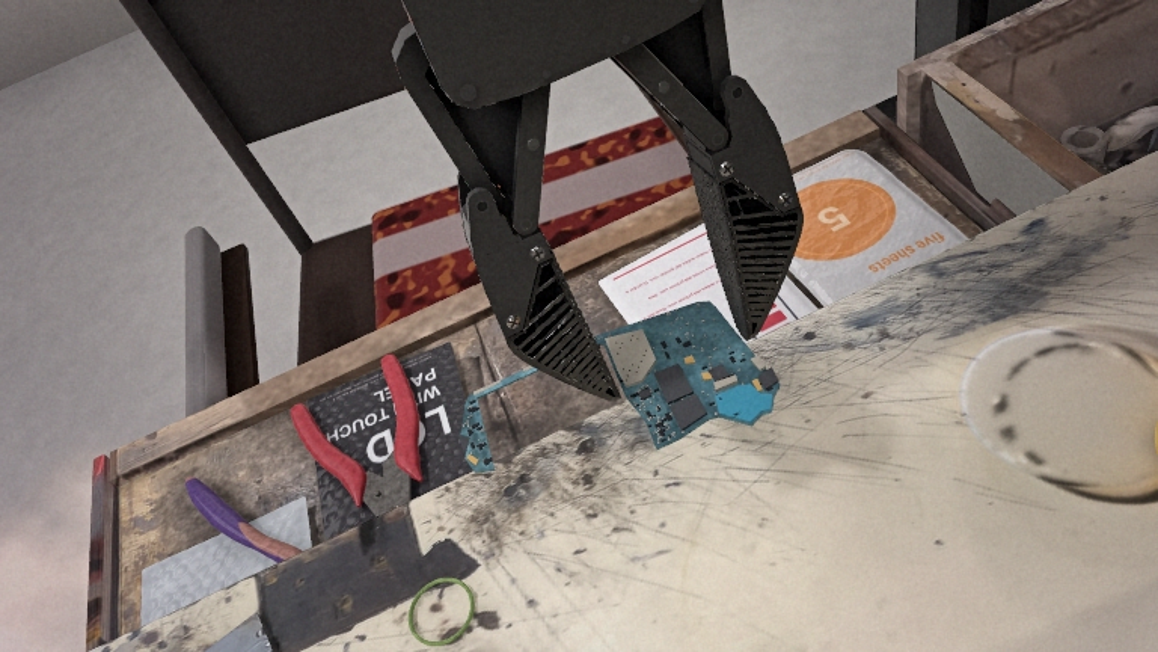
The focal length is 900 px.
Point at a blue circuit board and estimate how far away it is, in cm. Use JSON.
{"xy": [691, 344], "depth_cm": 33.5}
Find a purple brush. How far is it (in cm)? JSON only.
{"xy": [223, 519], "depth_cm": 49.5}
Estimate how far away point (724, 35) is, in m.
0.27
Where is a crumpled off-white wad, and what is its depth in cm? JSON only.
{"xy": [1134, 129], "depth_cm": 62.3}
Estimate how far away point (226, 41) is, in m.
0.94
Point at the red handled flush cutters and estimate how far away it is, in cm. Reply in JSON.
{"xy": [361, 486], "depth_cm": 49.3}
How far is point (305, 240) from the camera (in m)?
1.12
